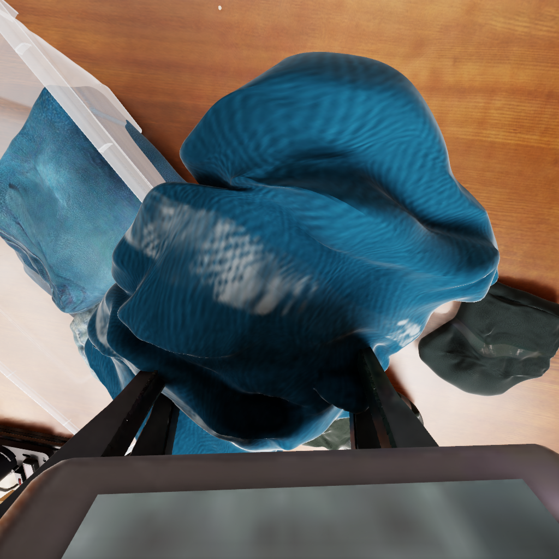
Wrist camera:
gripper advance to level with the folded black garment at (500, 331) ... 11.0cm
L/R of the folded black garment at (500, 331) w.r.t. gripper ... right
